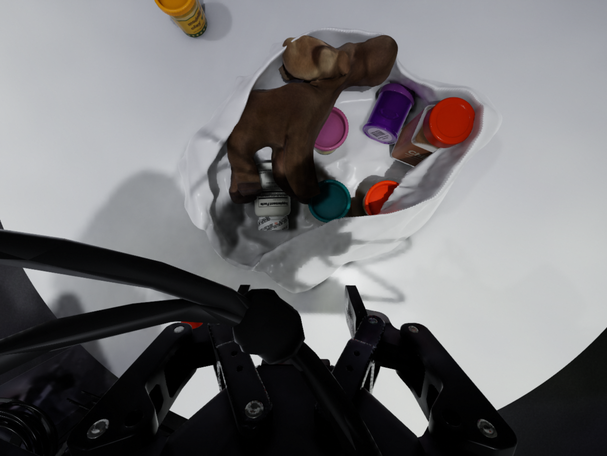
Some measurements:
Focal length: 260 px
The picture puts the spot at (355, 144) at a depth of 13.7 inches.
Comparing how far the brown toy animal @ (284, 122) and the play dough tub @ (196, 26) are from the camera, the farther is the play dough tub.
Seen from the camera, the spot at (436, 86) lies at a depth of 10.3 inches.
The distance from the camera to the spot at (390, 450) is 3.1 inches.
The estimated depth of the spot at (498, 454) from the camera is 3.1 inches.
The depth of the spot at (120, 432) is 3.2 inches.
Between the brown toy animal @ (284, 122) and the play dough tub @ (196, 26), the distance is 8.5 inches.
